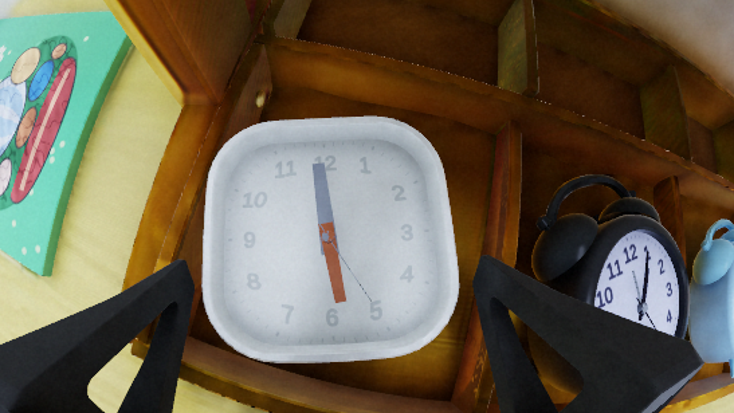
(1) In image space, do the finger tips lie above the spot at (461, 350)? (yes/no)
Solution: yes
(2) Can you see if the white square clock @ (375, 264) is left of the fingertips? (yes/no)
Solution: no
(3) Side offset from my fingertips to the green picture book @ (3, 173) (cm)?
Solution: left: 22.9 cm
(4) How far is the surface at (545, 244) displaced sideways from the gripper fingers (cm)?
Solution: right: 8.9 cm
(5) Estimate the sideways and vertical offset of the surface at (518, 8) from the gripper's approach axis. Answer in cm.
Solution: right: 10.8 cm, up: 8.9 cm
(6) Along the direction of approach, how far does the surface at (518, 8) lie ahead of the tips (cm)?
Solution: around 10.3 cm
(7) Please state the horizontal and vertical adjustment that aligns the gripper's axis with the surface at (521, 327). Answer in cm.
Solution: right: 9.3 cm, down: 5.3 cm
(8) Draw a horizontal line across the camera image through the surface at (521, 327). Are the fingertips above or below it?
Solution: above
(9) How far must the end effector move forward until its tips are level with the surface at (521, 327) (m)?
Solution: around 0.006 m
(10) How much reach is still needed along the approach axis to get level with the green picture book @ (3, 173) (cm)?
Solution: around 6.0 cm
